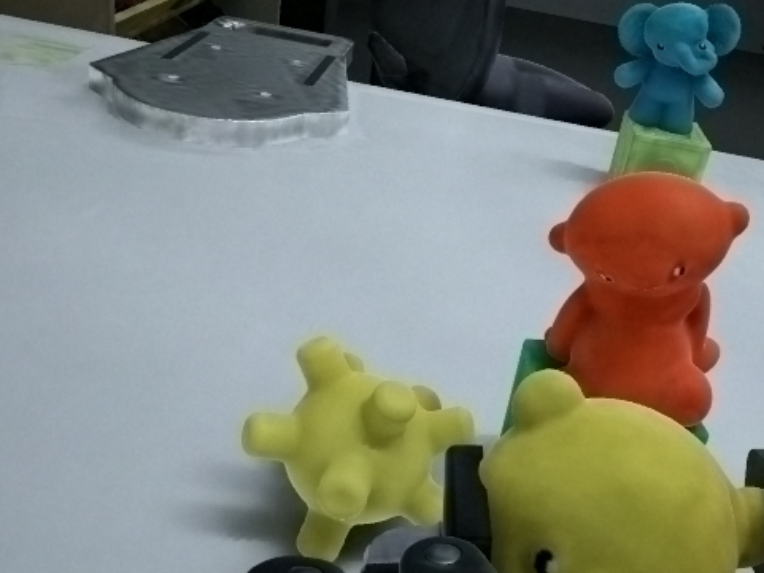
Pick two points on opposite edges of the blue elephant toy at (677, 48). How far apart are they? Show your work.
Actual span ≈ 8.6 cm
Edges: (672, 133), (680, 3)
Span in the image = √((680 - 672)² + (133 - 3)²) = 130 px
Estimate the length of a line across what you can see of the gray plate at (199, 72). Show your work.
Actual span ≈ 18.8 cm
Edges: (89, 72), (347, 89)
Span in the image = √((347 - 89)² + (89 - 72)²) = 259 px
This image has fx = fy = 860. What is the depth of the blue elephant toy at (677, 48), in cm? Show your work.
Distance = focal length × actual span / span in the image = 860 × 8.6 / 130 = 56.9 cm
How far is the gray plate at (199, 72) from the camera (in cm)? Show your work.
Distance = focal length × actual span / span in the image = 860 × 18.8 / 259 = 62.4 cm
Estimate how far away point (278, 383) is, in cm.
36.5
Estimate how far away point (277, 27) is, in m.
0.81
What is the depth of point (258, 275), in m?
0.44
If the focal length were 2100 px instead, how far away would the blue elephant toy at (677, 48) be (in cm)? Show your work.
Distance = focal length × actual span / span in the image = 2100 × 8.6 / 130 = 138.9 cm
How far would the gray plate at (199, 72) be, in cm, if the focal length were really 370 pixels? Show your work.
Distance = focal length × actual span / span in the image = 370 × 18.8 / 259 = 26.9 cm
